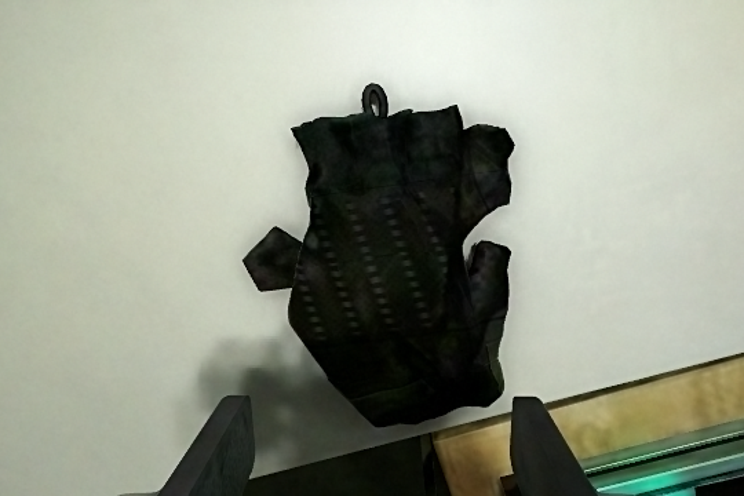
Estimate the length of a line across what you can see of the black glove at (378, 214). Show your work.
Physical size ≈ 16.9 cm
Edges: (370, 424), (383, 89)
Size in the image = sqrt((383 - 370)^2 + (424 - 89)^2) = 335 px
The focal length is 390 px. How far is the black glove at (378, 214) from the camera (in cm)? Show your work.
Depth = focal length * physical size / size in the image = 390 * 16.9 / 335 = 19.7 cm
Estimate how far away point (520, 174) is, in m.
0.206
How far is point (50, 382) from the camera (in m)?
0.235
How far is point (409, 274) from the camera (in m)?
0.192
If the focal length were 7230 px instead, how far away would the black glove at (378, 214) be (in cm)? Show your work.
Depth = focal length * physical size / size in the image = 7230 * 16.9 / 335 = 364.7 cm
